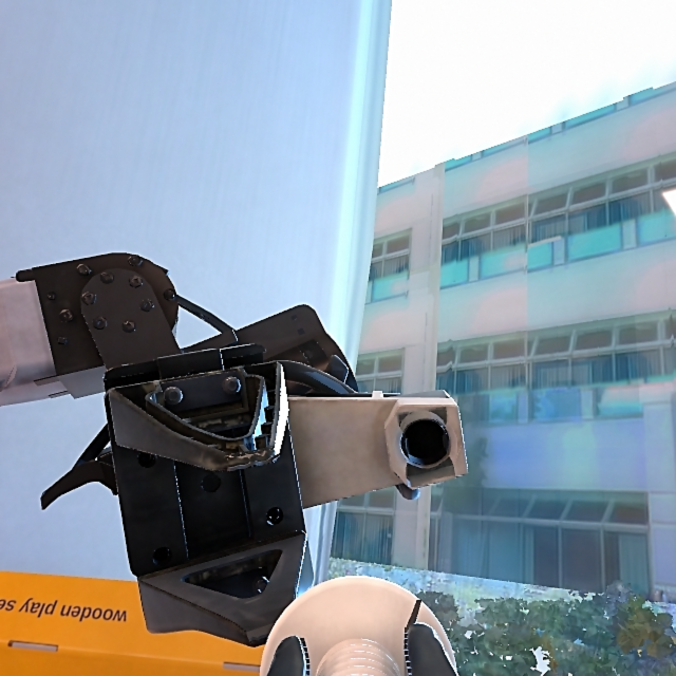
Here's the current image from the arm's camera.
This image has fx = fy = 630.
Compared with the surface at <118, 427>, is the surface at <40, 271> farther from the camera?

yes

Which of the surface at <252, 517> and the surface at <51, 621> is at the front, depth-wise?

the surface at <252, 517>

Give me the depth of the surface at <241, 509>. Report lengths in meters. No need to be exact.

0.25 metres

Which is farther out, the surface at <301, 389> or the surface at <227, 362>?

the surface at <301, 389>

